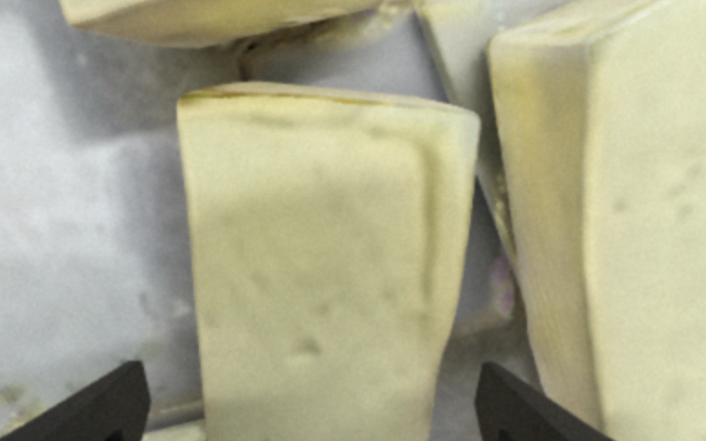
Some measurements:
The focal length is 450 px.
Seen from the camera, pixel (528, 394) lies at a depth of 9 cm.
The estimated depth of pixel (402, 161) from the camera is 10 cm.
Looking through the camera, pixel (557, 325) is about 12 cm away.
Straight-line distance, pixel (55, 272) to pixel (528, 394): 15 cm.
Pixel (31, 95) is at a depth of 14 cm.
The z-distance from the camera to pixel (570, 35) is 8 cm.
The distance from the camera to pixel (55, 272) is 15 cm.
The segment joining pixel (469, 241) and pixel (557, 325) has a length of 5 cm.
